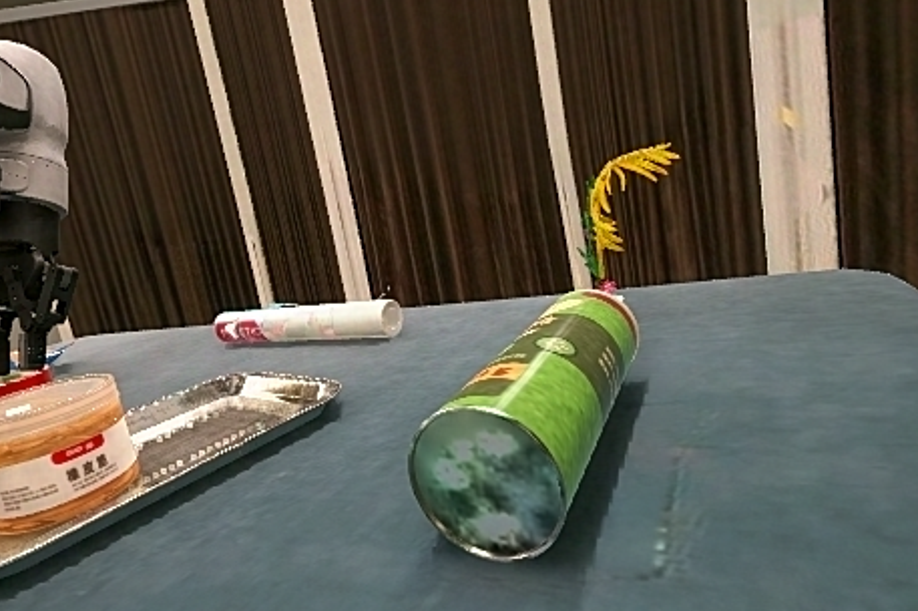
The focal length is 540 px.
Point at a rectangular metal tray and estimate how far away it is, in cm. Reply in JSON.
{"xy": [278, 406], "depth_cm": 45.2}
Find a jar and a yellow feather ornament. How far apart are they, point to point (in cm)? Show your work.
Jar: at (13, 491), depth ~ 30.1 cm
Yellow feather ornament: at (595, 191), depth ~ 50.6 cm
Gap in the image plane ~ 43.8 cm
Depth gap = 50.6 - 30.1 = 20.5 cm
Straight-line distance = sqrt(gap in the image plane**2 + depth gap**2) = sqrt(43.8**2 + 20.5**2) = 48.4 cm
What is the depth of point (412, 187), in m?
1.046
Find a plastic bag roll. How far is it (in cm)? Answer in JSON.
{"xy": [316, 318], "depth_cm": 66.8}
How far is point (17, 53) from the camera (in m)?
0.564
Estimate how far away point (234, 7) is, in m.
1.188
